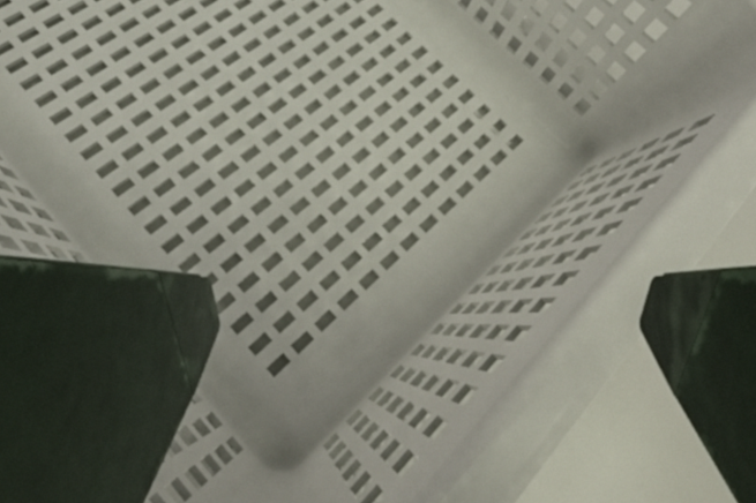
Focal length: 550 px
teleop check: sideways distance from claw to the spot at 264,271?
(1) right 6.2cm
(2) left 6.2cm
2
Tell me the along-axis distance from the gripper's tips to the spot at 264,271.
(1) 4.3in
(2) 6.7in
1
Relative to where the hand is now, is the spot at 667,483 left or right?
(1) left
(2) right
2
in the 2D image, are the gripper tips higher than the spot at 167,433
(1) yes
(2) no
1
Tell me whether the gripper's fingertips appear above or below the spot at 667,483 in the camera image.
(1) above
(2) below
1
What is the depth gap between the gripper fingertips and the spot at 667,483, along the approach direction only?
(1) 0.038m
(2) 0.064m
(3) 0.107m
2
